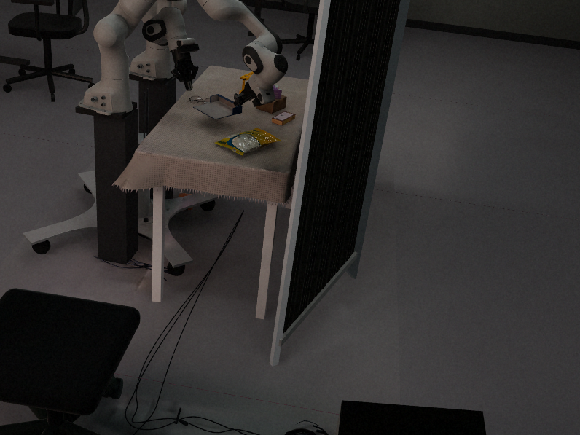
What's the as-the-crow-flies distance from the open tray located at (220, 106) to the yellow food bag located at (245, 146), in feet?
1.1 feet
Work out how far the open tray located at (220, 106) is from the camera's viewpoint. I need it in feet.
9.7 feet
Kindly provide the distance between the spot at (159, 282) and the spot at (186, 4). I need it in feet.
4.2 feet
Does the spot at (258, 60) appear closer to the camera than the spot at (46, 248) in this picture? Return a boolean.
True
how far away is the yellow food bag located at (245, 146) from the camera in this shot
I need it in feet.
8.8 feet
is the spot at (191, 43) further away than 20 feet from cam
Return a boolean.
False
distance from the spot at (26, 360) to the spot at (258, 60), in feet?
4.5 feet
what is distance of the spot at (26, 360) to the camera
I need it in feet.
6.2 feet
